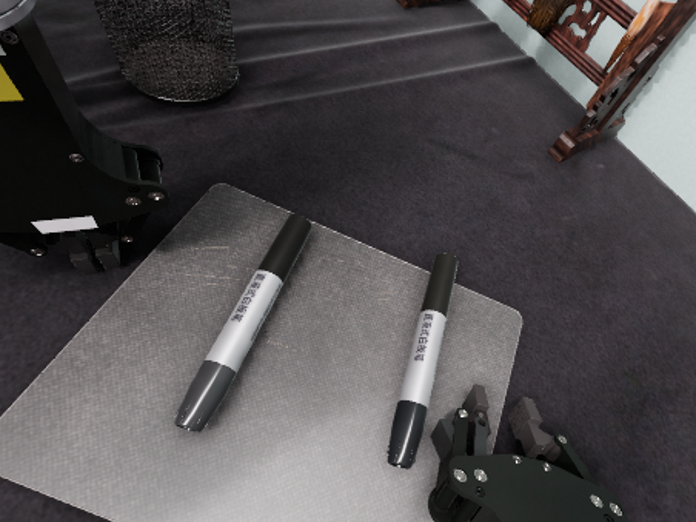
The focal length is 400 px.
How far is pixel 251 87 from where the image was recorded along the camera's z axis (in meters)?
0.364

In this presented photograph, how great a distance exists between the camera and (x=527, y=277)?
0.286 meters

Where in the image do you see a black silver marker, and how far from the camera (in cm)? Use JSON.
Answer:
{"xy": [287, 247], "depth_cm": 25.4}

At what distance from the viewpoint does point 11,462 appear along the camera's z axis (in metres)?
0.198

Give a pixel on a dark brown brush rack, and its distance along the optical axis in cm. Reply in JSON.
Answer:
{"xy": [656, 46], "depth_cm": 29.4}

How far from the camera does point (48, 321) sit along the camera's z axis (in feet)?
0.785

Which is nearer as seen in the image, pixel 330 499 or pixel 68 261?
pixel 330 499

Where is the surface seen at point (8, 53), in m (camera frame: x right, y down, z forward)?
(-0.100, -0.061, 0.149)

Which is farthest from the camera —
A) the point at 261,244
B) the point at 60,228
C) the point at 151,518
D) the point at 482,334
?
the point at 261,244

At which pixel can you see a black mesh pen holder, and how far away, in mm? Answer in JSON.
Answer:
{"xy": [222, 88], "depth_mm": 339}

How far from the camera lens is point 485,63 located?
435mm

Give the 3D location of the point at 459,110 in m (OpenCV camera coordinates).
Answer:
(0.115, -0.143, 0.387)

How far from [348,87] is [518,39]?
0.814 feet

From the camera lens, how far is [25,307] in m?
0.243

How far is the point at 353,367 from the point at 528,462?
0.356 ft

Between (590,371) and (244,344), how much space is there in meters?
0.227

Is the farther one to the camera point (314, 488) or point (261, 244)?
point (261, 244)

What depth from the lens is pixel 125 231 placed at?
23.6 centimetres

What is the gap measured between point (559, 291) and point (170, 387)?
0.871 feet

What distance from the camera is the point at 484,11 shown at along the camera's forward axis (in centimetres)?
50.4
